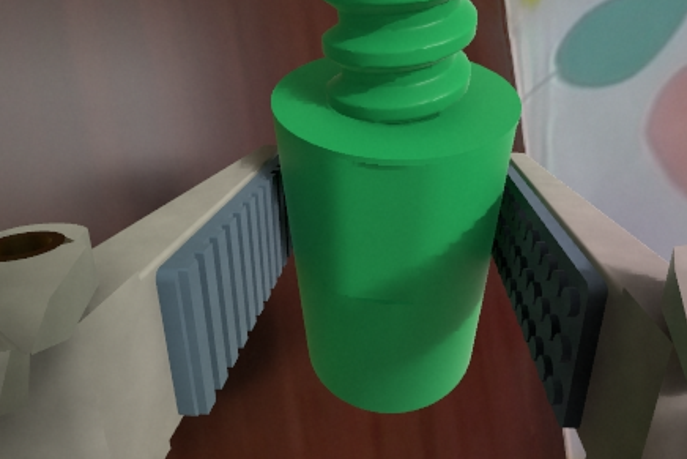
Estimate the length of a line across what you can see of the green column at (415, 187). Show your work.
Real size ≈ 3.6 cm
Endpoints: (284, 187), (504, 187)
Size in pixels = 504 - 284 = 220 px
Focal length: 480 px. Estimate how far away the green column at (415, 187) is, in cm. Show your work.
Distance from the camera = focal length × real size / size in pixels = 480 × 3.6 / 220 = 7.9 cm
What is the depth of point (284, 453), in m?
0.20
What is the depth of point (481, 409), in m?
0.28
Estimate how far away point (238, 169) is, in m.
0.08
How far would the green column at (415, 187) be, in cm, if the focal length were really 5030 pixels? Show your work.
Distance from the camera = focal length × real size / size in pixels = 5030 × 3.6 / 220 = 82.3 cm
